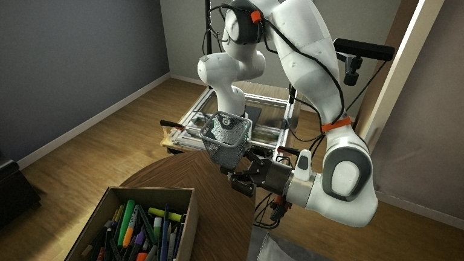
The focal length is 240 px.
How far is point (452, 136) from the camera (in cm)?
145.6
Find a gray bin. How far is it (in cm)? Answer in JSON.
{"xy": [231, 147], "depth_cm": 52.3}
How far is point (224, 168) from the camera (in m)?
0.618
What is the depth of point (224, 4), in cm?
49.3
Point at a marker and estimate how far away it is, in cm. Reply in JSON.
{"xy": [129, 231], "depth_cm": 51.4}
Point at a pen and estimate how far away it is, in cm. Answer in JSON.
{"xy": [162, 249], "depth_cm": 48.6}
